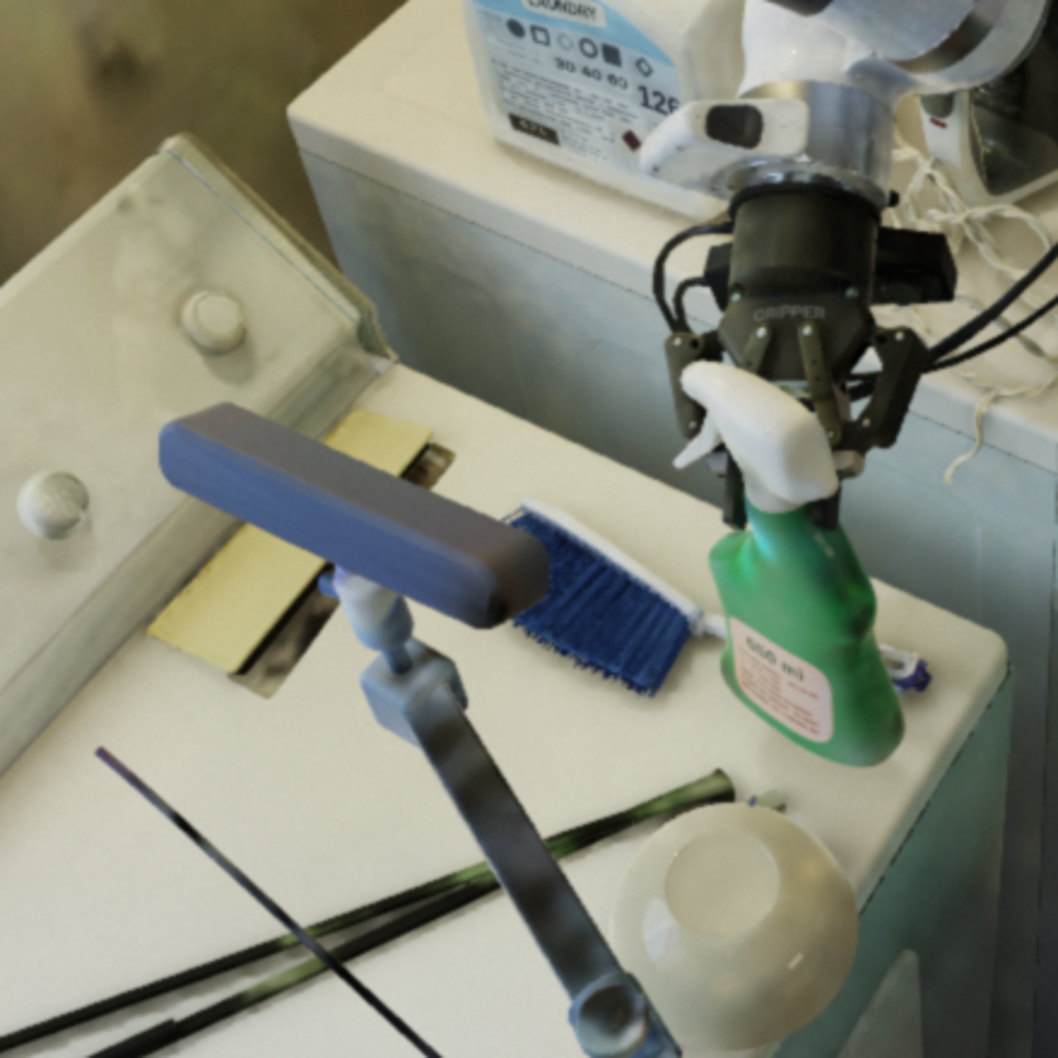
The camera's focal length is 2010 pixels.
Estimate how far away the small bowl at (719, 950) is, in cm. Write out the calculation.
Physical span ≈ 13.3 cm
Edges: (664, 824), (809, 1023)
Apparent span = √((809 - 664)² + (1023 - 824)²) = 246 px
Distance from the camera = focal length · physical span / apparent span = 2010 · 13.3 / 246 = 108.7 cm
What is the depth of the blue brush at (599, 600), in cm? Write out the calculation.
Physical span ≈ 7.5 cm
Edges: (564, 655), (629, 556)
Apparent span = √((629 - 564)² + (655 - 556)²) = 118 px
Distance from the camera = focal length · physical span / apparent span = 2010 · 7.5 / 118 = 127.8 cm
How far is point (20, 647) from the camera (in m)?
1.217
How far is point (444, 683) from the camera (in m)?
0.839
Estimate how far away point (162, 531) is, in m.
1.289
